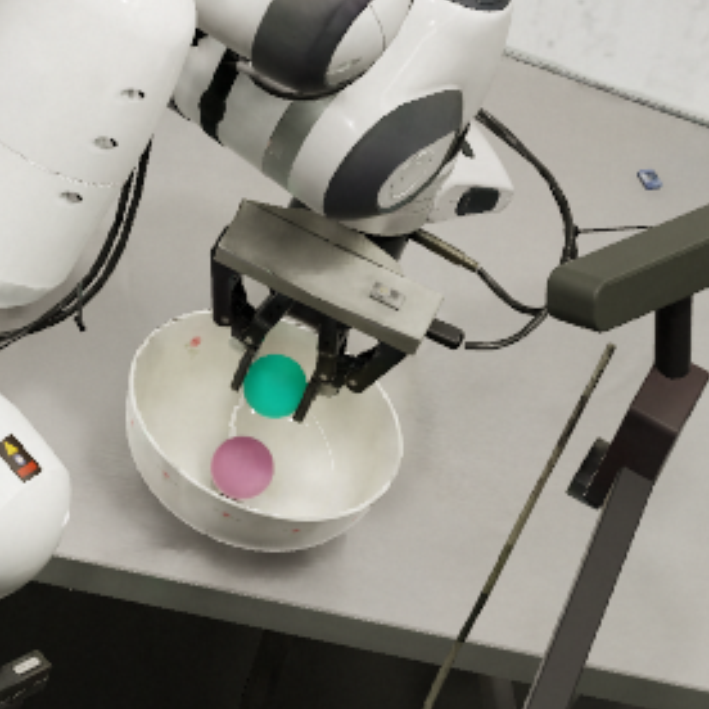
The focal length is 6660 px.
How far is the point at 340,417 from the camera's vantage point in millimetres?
4159

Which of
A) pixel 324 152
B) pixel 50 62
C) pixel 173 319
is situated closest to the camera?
pixel 50 62

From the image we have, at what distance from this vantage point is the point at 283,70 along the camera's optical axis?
3446mm

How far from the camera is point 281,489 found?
414.2 centimetres

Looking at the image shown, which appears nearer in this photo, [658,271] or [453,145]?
[658,271]

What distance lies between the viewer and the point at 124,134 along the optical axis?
3.419 meters

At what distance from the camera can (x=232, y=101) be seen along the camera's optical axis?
12.597 ft

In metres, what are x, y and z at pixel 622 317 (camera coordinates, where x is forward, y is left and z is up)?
(3.463, -0.140, 0.019)

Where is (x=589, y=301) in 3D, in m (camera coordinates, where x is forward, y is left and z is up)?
(3.444, -0.122, 0.027)

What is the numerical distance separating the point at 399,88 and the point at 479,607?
332 mm

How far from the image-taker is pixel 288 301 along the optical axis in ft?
13.250

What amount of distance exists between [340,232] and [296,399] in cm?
17.2

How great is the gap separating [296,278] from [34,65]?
55.1cm

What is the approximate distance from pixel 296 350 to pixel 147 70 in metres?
0.772

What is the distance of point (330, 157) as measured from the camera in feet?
12.527

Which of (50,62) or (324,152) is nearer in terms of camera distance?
(50,62)

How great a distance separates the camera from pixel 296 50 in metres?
3.432
